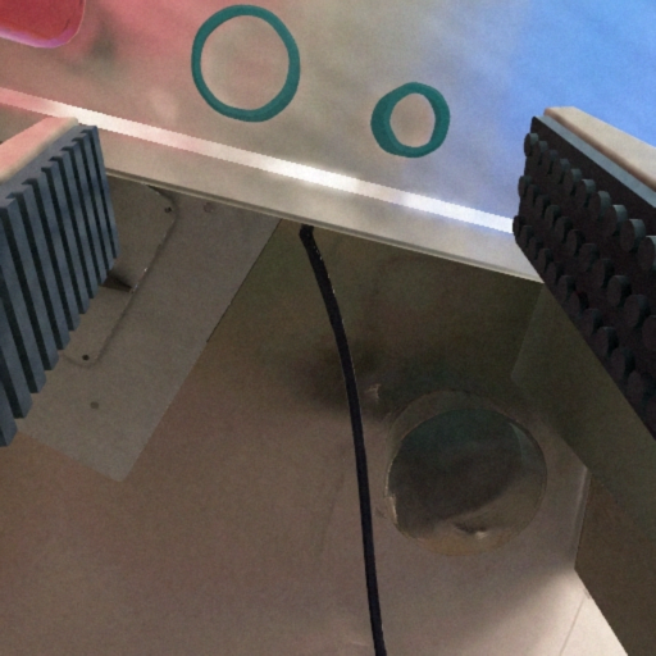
Q: The teal ring at (282, 98) and the spot at (255, 232): which is further from the camera? Tell me briefly.
A: My answer is the spot at (255, 232).
Q: The spot at (64, 437) and the spot at (105, 203): which is further from the camera? Tell me briefly.
A: My answer is the spot at (64, 437).
Q: The spot at (573, 121) and the spot at (144, 406): which is further from the camera? Tell me briefly.
A: My answer is the spot at (144, 406).
Q: i need the depth for the spot at (183, 217)
Tell me briefly.
A: I'd estimate 850 mm.
Q: Give me the depth of the spot at (183, 273). Tell me briefly.
A: The depth is 870 mm.
